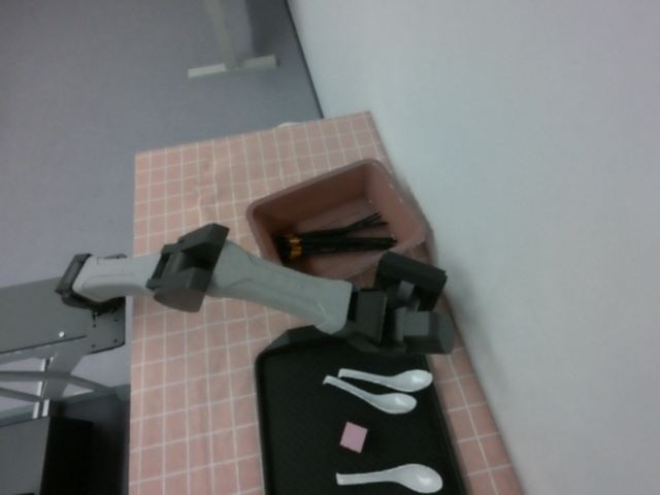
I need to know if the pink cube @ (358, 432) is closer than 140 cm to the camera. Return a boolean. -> true
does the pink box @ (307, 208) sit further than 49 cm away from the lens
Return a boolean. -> true
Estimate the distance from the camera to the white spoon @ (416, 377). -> around 67.2 cm
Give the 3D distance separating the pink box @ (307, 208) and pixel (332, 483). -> around 50.6 cm
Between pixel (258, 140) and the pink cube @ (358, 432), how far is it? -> around 70.4 cm
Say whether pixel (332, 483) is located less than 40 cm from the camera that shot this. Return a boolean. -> false
